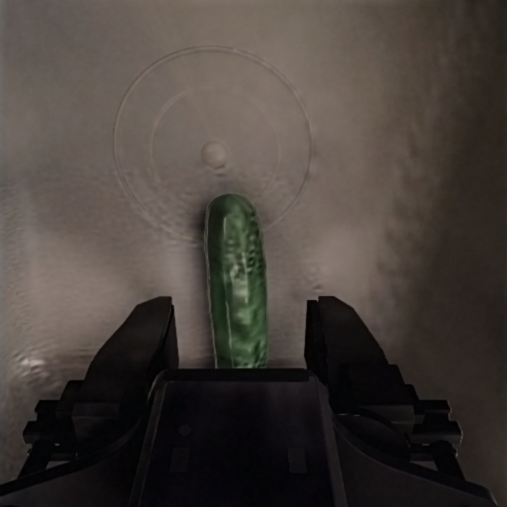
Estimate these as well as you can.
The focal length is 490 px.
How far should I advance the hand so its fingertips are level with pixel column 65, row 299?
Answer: 1.6 centimetres
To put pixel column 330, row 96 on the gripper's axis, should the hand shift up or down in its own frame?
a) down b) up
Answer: b)
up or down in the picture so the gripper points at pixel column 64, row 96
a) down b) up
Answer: b)
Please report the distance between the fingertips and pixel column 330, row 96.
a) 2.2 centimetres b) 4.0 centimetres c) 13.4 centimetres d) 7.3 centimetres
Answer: d)
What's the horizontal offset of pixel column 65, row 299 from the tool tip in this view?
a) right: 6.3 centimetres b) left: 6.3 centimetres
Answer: b)
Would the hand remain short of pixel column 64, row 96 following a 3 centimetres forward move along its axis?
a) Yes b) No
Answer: b)
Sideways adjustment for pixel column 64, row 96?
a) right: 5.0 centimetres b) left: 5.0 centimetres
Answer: b)
